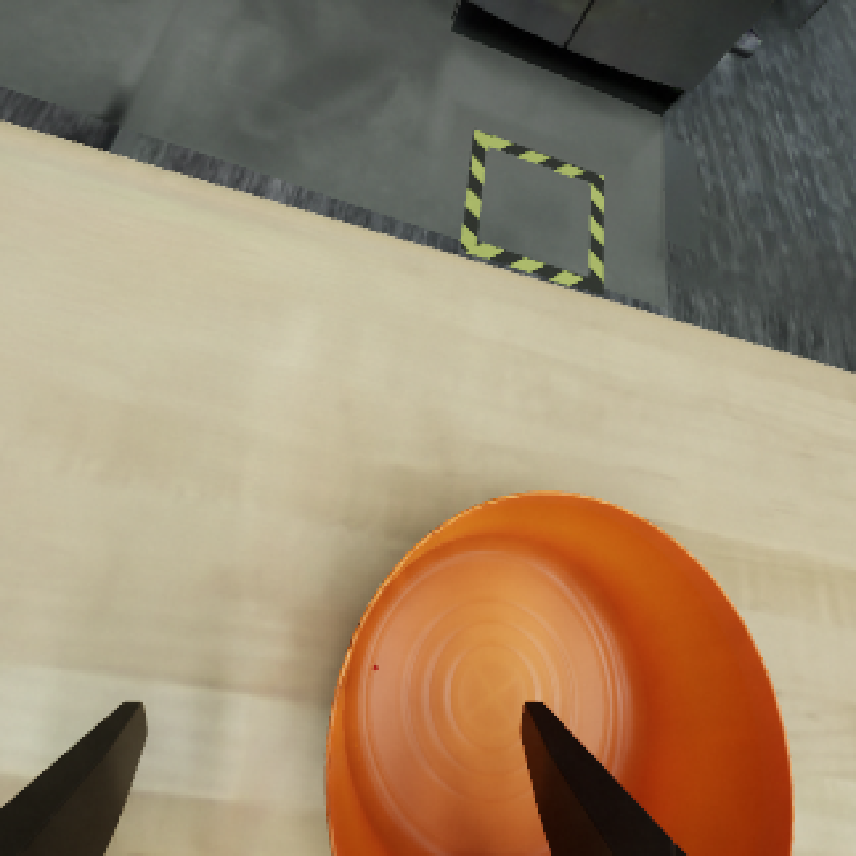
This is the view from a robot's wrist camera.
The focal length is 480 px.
On the wrist cam picture, point (504, 470) is away from where the fingers aim, vertically, by 1 inch up.
To line the gripper up with point (504, 470), it needs to move 2 inches to the right.
The distance separating point (258, 796) from the fingertips is 2 inches.
